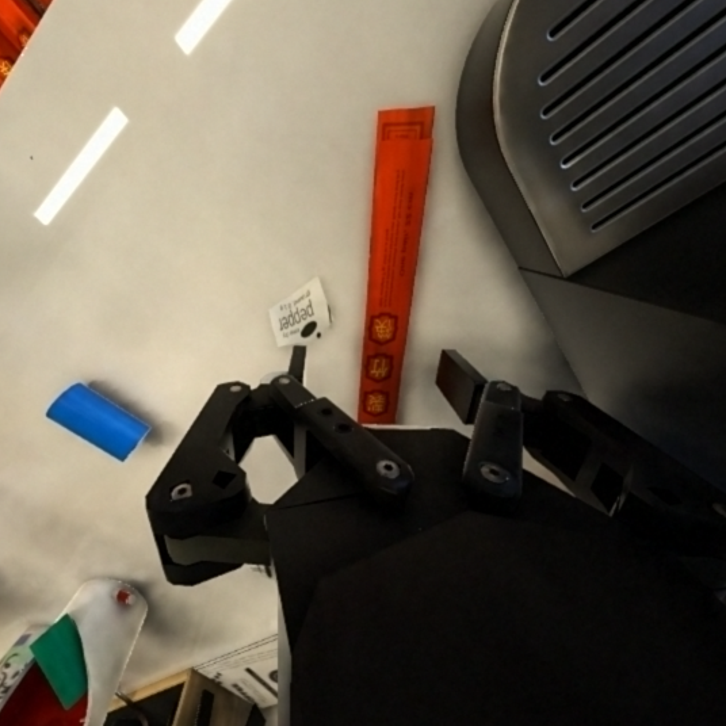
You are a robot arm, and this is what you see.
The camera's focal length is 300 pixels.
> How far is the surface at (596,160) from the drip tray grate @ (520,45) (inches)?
Estimated: 2.1 inches.
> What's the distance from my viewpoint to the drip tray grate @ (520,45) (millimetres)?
That's 119 millimetres.
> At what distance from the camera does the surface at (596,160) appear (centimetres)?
Approximately 14.1 centimetres.
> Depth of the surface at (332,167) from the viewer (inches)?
It's roughly 6.2 inches from the lens.
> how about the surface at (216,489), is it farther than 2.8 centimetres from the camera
yes
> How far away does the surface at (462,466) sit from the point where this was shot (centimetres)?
9.4 centimetres, roughly.
